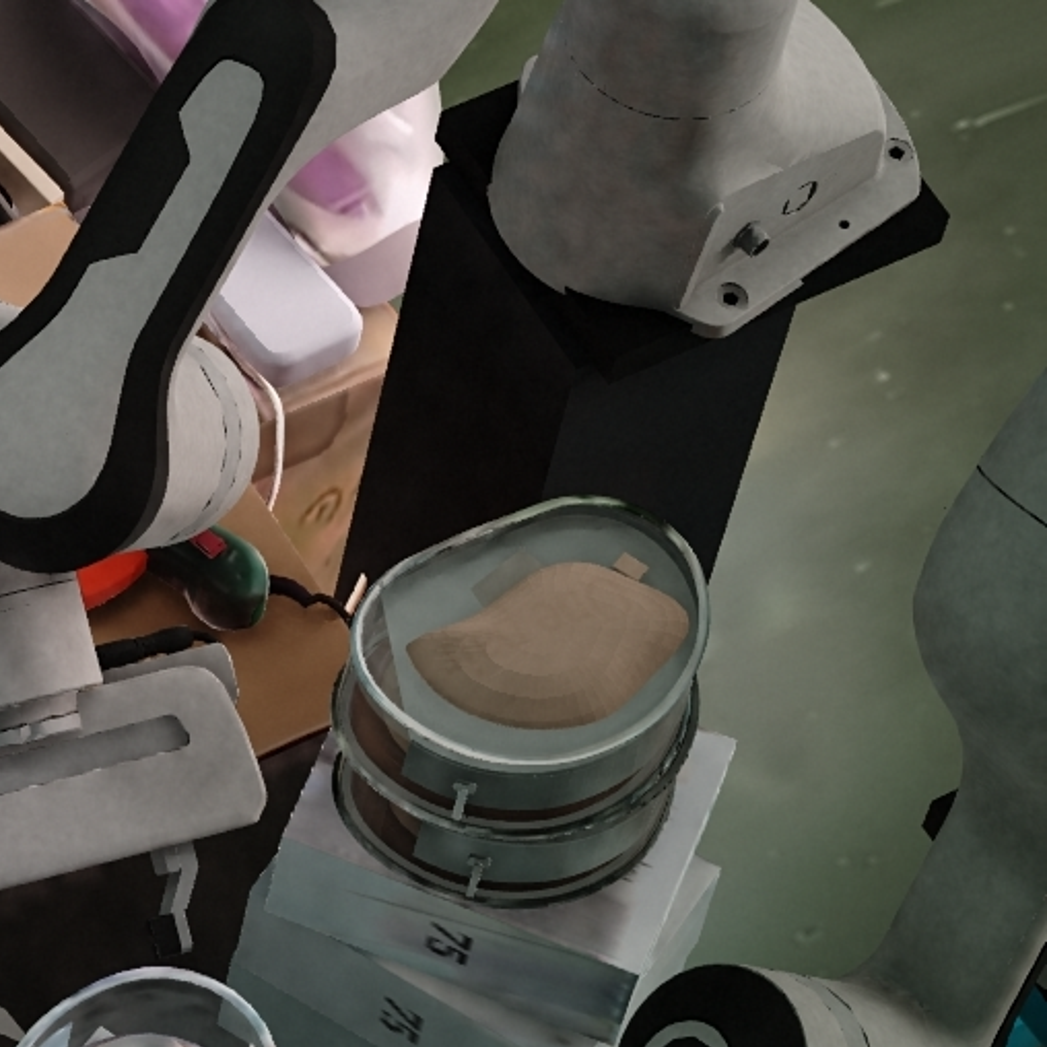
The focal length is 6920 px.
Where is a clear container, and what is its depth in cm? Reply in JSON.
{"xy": [454, 668], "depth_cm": 299.5}
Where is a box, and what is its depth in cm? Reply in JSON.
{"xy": [349, 899], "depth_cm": 310.6}
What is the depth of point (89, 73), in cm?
385.5
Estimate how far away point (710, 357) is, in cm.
355.0
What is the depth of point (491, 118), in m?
3.531
